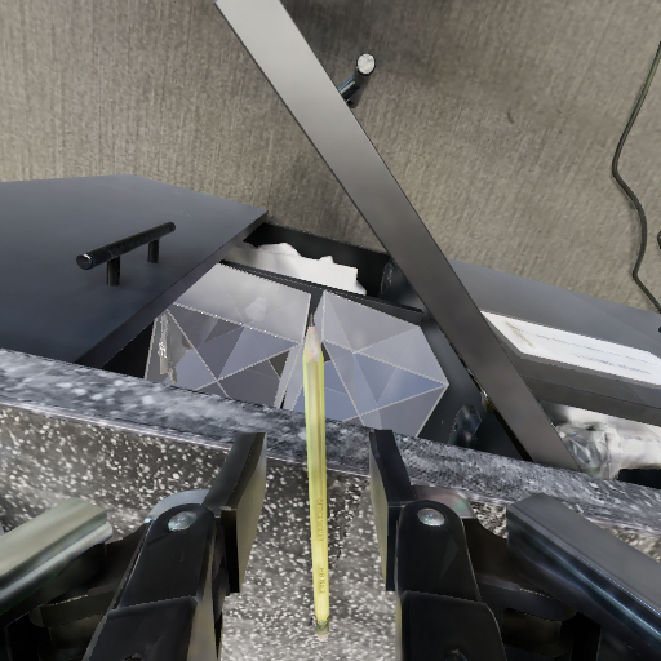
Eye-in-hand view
Question: closest to cam between the spot at pixel (103, 56) and the yellow pencil @ (315, 465)?
Answer: yellow pencil @ (315, 465)

Question: How much distance separates the camera from the open cabinet door @ (302, 92)? In meters, please. Digits only.
Answer: 0.14

Question: between the spot at pixel (278, 36) and the spot at pixel (640, 162) which is further from camera
Answer: spot at pixel (640, 162)

Question: Depth to the spot at pixel (122, 13), please. In meters, please. Digits only.
Answer: 0.79

Question: How far back from the lens is the spot at pixel (550, 289)? In meters, please. Digits only.
Answer: 0.85

